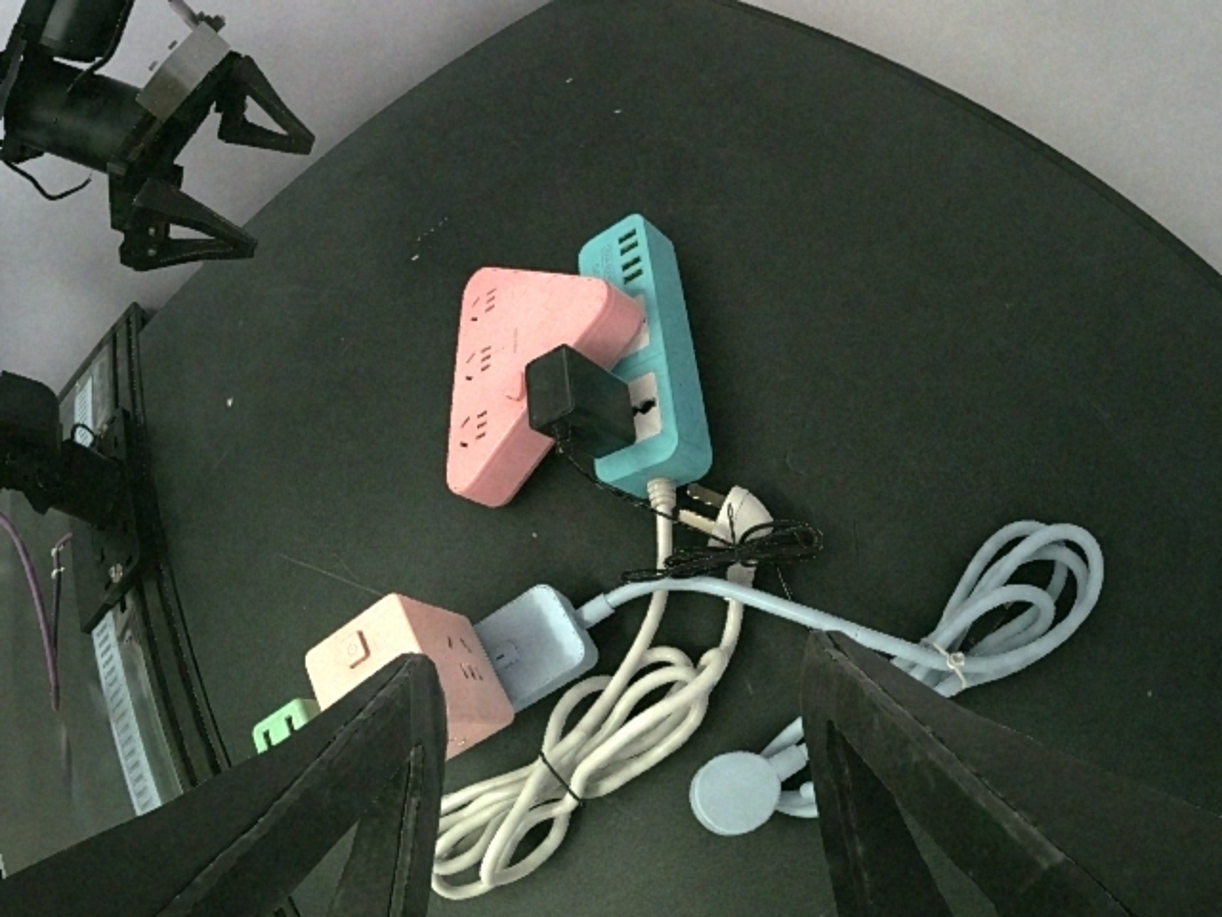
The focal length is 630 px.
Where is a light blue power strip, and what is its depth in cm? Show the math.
Position in the image: (556, 640)
Opposite edges: (492, 669), (606, 601)
Apparent size = sqrt((606 - 492)^2 + (669 - 601)^2) = 133 px
Physical size ≈ 6.3 cm
Distance = focal length * physical size / apparent size = 630 * 6.3 / 133 = 29.8 cm
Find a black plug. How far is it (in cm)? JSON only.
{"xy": [560, 413], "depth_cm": 26.1}
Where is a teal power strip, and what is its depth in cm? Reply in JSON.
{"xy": [632, 272], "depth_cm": 33.2}
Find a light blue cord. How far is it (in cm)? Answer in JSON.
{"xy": [787, 608], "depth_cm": 24.2}
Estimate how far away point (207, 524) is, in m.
0.41
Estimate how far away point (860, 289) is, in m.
0.34
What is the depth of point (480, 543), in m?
0.34
